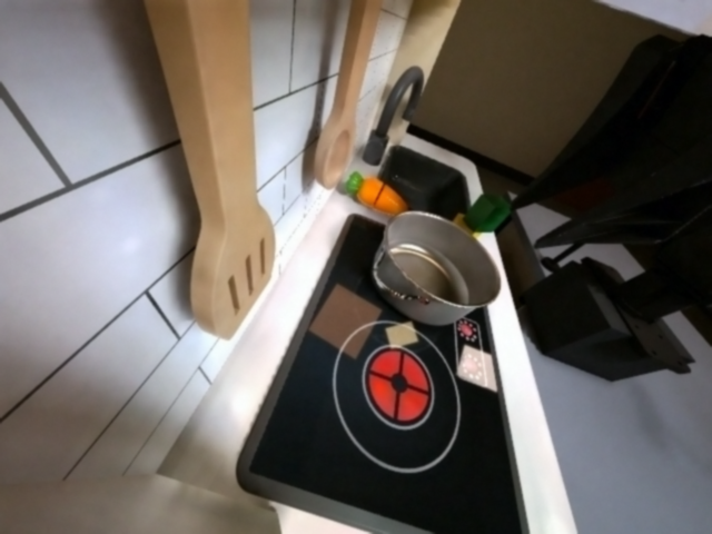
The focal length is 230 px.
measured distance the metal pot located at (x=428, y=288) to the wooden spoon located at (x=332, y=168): 164 mm
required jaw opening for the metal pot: 116 mm
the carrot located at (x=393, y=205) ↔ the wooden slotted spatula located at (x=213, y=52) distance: 290 mm
